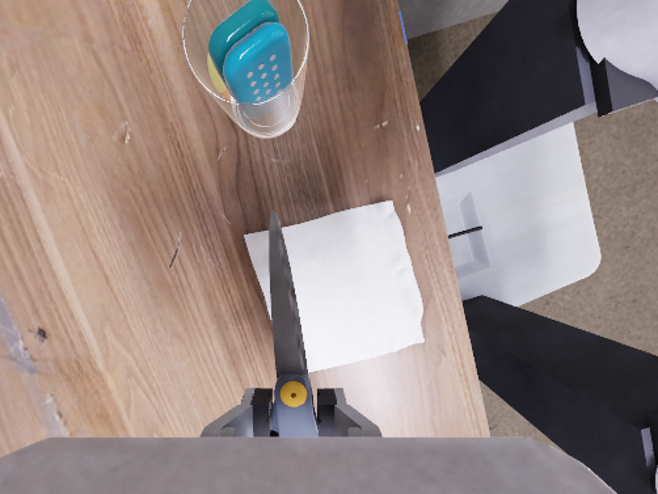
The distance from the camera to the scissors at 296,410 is 13.3 centimetres.
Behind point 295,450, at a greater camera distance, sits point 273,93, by 13.3 centimetres.
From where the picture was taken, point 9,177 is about 23.5 centimetres away.
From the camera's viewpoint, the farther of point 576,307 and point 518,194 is point 576,307.
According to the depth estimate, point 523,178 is 79.0 centimetres from the camera.
